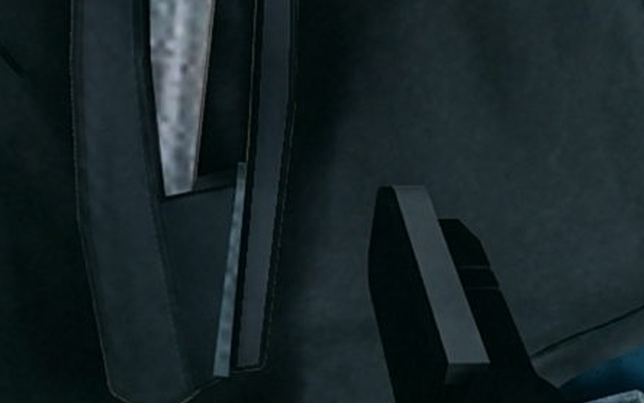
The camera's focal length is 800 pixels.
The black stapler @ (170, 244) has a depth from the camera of 182 mm.
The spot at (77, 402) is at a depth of 207 mm.
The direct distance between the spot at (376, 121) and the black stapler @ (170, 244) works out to 60 mm.
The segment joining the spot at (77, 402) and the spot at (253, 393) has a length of 47 mm.
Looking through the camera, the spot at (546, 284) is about 212 mm away.
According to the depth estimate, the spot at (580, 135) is 202 mm from the camera.
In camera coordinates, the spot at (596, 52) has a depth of 197 mm.
